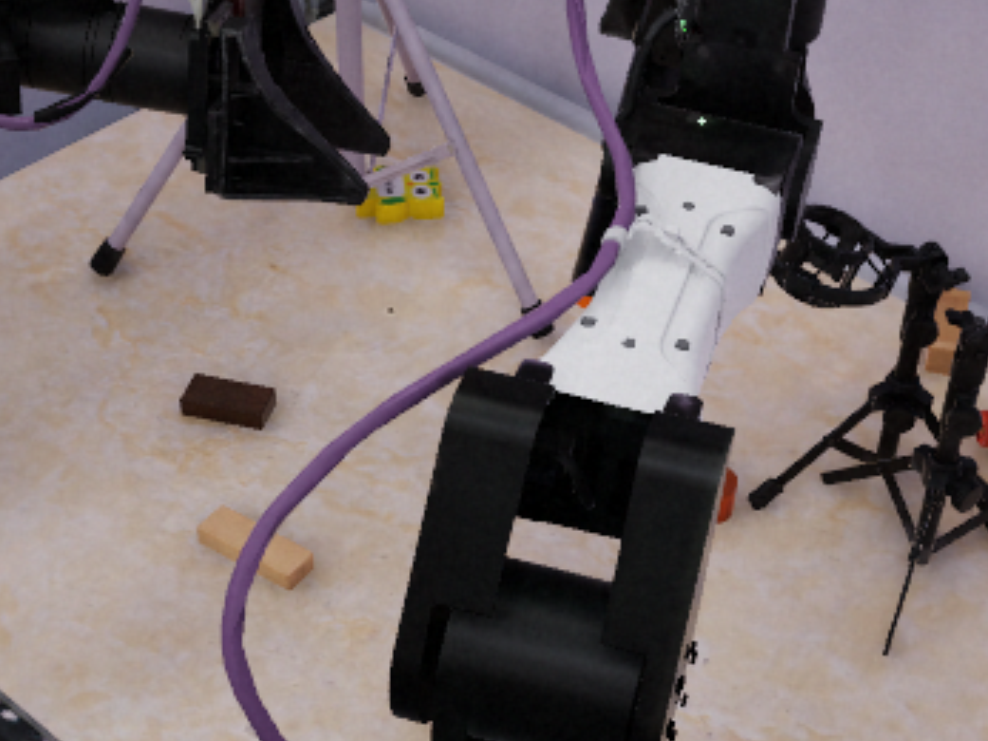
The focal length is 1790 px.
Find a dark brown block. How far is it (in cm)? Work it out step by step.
Pixel: (257, 397)
Edges: (185, 392), (273, 410)
Span in the image = √((273 - 185)² + (410 - 392)²) = 90 px
True span ≈ 6.3 cm
Distance from the camera = focal length · true span / span in the image = 1790 · 6.3 / 90 = 125.3 cm
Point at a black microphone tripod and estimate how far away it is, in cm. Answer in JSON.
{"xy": [932, 263], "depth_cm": 112.6}
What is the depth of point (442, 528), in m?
0.579
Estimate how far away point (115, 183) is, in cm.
146.6
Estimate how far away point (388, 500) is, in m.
1.217
